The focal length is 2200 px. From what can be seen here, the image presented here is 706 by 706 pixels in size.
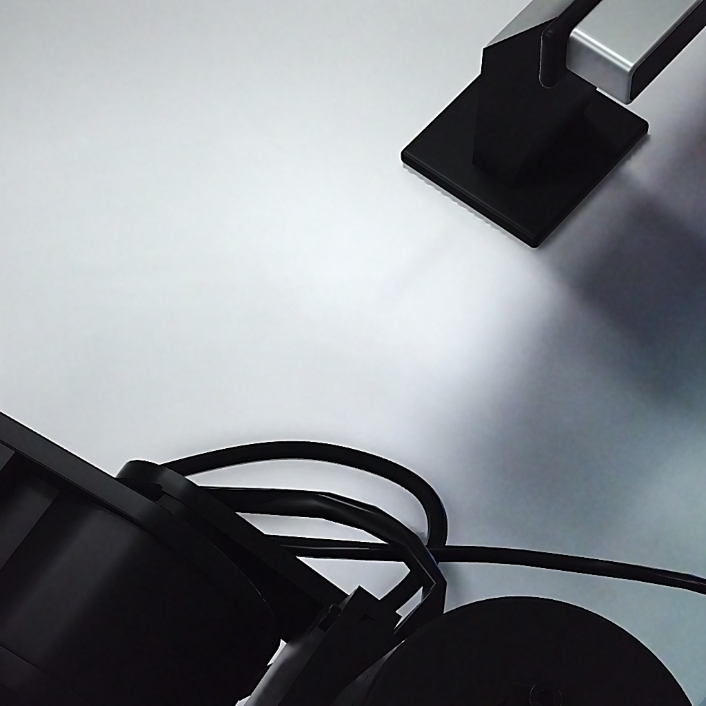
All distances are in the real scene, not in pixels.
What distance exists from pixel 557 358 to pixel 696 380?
0.046 meters

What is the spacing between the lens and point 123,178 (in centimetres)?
76.5

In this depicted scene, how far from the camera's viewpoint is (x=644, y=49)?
64.5 cm

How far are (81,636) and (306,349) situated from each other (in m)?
0.343

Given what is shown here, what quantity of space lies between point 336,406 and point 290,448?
0.039 m

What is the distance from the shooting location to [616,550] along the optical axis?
68.6 cm

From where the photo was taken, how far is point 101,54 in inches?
31.24

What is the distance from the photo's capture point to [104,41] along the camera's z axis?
797 millimetres

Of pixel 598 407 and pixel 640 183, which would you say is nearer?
pixel 598 407

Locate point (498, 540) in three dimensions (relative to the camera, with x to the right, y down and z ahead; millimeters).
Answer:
(46, 59, 689)

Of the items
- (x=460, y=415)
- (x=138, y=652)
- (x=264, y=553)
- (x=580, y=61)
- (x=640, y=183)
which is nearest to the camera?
(x=138, y=652)

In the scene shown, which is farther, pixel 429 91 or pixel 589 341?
pixel 429 91

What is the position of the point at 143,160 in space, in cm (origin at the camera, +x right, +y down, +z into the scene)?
(-7.3, -6.7, 76.8)

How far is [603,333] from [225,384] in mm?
126

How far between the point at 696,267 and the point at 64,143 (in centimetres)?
22.4

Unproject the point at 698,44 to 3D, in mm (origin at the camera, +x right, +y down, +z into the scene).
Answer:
(124, -111, 791)

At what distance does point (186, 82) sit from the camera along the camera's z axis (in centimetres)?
78.6

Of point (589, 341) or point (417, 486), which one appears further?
point (589, 341)

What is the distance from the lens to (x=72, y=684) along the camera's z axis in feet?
1.266

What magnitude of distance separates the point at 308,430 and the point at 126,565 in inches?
12.43

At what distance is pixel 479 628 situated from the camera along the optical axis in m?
0.348

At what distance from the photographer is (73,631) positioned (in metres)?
0.390

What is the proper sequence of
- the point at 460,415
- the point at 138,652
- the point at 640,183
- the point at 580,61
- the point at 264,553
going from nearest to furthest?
1. the point at 138,652
2. the point at 264,553
3. the point at 580,61
4. the point at 460,415
5. the point at 640,183
